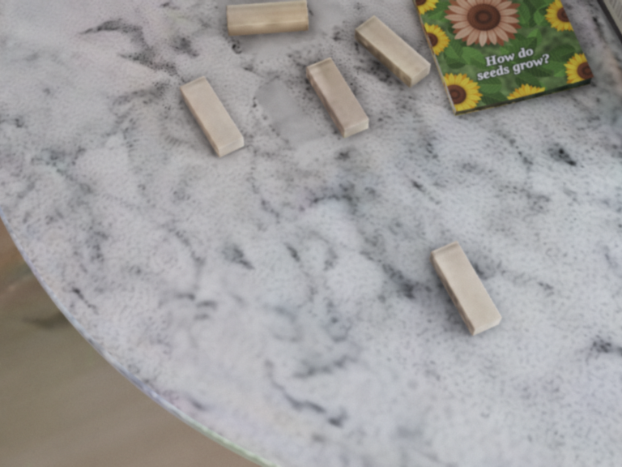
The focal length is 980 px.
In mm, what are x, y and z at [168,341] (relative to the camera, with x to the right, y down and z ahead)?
(-114, 86, 783)

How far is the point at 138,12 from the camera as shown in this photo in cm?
93.2

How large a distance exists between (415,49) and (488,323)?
0.283 m

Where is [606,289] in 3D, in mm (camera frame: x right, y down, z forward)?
(244, 46, 802)

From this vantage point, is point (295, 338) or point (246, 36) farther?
point (246, 36)

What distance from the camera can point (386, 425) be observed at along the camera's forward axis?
752 mm

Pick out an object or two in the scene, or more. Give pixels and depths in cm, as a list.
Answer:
- wooden block (227, 132): 85.4 cm

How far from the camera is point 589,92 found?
0.890 m

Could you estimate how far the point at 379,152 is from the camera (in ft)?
2.829

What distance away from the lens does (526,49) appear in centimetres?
89.7

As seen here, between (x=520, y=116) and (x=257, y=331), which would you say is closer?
(x=257, y=331)

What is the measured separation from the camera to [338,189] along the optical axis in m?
0.845

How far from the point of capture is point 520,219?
83.2cm

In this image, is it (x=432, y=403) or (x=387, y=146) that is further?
(x=387, y=146)

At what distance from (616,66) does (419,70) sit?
18.8 centimetres

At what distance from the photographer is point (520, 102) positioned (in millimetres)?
885

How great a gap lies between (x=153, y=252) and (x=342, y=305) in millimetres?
165

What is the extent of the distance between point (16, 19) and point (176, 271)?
0.310 m
